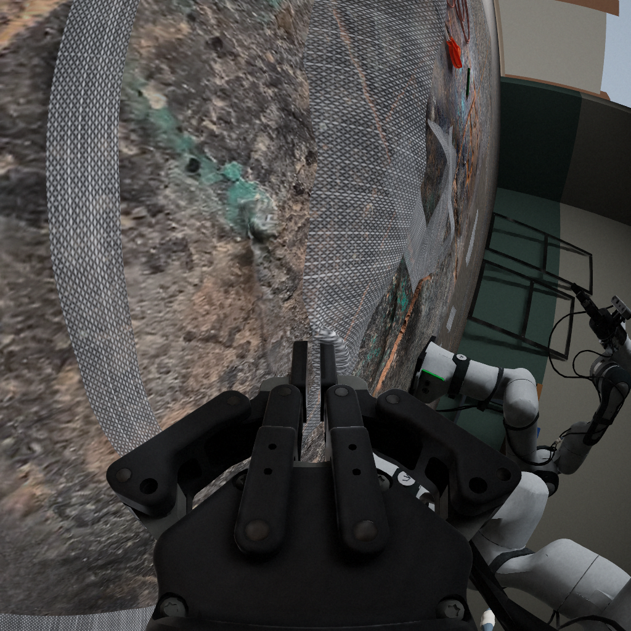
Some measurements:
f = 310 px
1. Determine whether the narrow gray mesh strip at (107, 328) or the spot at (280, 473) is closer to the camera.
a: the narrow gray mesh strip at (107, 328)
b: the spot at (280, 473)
b
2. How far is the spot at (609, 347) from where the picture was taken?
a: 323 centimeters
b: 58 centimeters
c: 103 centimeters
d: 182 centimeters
b
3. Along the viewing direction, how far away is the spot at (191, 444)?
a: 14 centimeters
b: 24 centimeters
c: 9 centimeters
c
